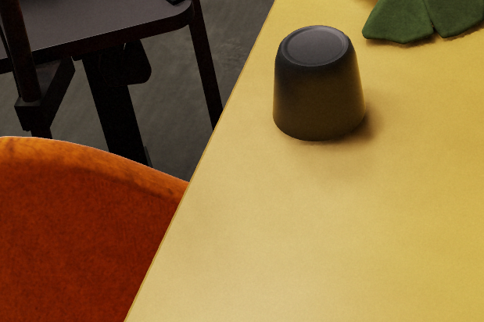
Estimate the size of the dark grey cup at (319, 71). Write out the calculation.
True size: about 9.6 cm
Edges: (319, 25), (319, 141)
Size in pixels = 141 - 25 = 116 px
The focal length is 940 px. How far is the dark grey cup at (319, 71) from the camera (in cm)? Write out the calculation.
Distance from the camera = focal length * true size / size in pixels = 940 * 9.6 / 116 = 77.8 cm
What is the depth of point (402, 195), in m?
0.720
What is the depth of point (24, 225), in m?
0.759
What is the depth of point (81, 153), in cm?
77.9
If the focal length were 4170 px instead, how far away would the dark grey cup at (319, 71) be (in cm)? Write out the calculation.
Distance from the camera = focal length * true size / size in pixels = 4170 * 9.6 / 116 = 345.1 cm
